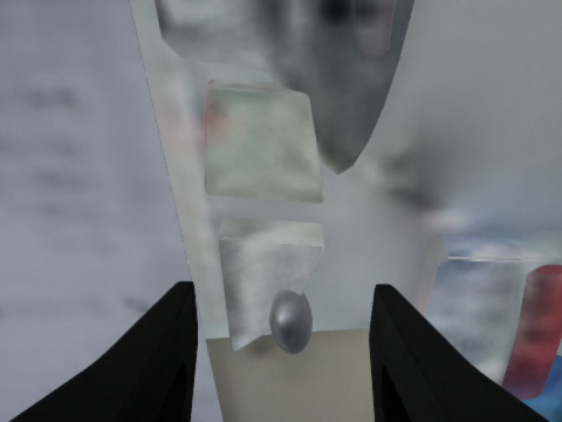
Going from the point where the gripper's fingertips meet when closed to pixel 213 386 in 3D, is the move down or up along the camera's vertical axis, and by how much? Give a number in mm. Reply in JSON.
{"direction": "down", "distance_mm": 36}

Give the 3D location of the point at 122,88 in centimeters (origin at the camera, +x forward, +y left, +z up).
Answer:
(13.5, 3.5, 2.7)

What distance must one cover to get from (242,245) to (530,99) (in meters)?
0.07

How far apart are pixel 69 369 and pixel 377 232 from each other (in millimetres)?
101

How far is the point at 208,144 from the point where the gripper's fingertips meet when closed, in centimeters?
4.4

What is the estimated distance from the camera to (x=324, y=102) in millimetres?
134

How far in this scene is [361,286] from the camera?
0.17 m

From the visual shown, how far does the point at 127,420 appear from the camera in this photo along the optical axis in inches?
2.77

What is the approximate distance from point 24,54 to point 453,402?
0.11m

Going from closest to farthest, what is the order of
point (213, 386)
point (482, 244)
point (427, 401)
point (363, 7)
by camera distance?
1. point (427, 401)
2. point (363, 7)
3. point (482, 244)
4. point (213, 386)

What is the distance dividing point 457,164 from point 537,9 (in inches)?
1.51

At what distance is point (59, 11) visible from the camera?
12.5 centimetres

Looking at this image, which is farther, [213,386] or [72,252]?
[213,386]

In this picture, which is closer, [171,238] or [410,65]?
[410,65]

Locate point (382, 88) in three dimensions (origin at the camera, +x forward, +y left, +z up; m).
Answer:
(0.134, -0.022, 0.026)

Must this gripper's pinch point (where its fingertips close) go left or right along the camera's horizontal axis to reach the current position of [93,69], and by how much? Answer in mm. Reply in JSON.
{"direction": "left", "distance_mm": 41}

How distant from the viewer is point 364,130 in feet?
0.46

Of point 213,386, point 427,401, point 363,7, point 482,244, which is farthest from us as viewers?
point 213,386

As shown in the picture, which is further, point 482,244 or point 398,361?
point 482,244

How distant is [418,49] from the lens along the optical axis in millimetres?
133

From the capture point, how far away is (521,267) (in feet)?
0.50

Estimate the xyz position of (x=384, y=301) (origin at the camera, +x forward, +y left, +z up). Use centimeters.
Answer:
(10.3, -1.7, -1.5)

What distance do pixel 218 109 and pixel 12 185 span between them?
0.06 m

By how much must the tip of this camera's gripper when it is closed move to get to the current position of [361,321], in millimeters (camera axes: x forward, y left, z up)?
(61, -23, -14)

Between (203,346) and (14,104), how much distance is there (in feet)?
0.28

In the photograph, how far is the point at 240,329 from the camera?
17.0 centimetres

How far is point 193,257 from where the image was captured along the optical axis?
0.17 meters
